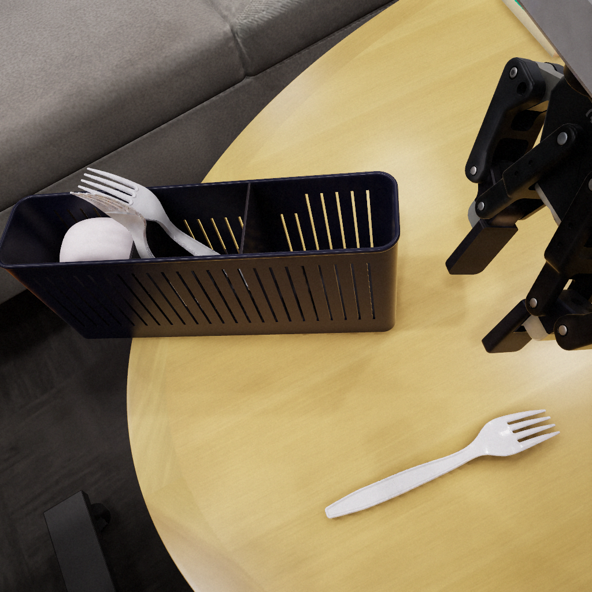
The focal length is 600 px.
**I'm trying to figure out if the spot at x=113, y=62 or the black cutlery holder at x=69, y=289 is closer to the camera. Which?**
The black cutlery holder at x=69, y=289

**I'm trying to figure out if the spot at x=106, y=393 or the white fork at x=499, y=429 is closer to the camera. Which?**
The white fork at x=499, y=429

**I'm trying to figure out if the spot at x=219, y=550 or the spot at x=20, y=424 is closer to the camera. Which?**
The spot at x=219, y=550

**I'm trying to figure out if the spot at x=129, y=300 or the spot at x=95, y=486 is closer to the camera. Which?**
The spot at x=129, y=300

**Give me the range from the camera to the spot at x=119, y=374. Give it in m. Roughly is fine.**
1.09 metres

